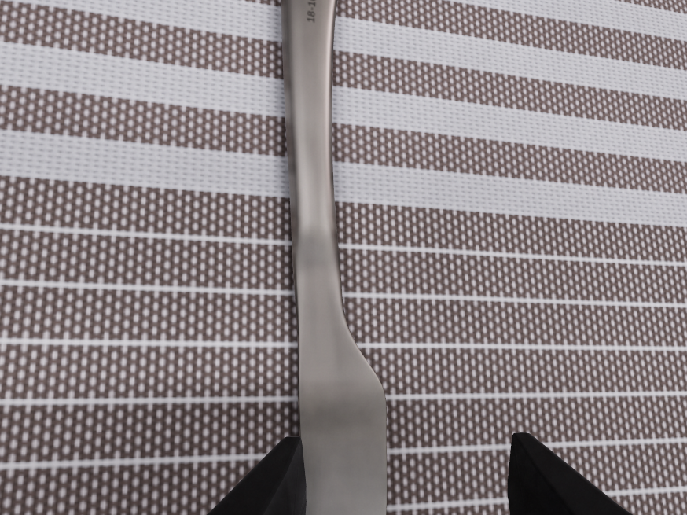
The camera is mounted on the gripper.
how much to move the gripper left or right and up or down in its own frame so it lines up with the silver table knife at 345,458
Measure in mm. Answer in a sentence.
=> It's 13 mm left and 19 mm down in the gripper's frame.
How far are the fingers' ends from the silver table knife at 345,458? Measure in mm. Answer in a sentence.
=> It's 33 mm.
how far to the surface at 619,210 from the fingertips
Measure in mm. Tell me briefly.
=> Something like 114 mm.
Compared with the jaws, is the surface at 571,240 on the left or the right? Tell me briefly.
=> right
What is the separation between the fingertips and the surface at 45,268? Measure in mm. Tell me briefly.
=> 90 mm, roughly.
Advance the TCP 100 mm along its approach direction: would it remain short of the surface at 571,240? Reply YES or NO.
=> NO
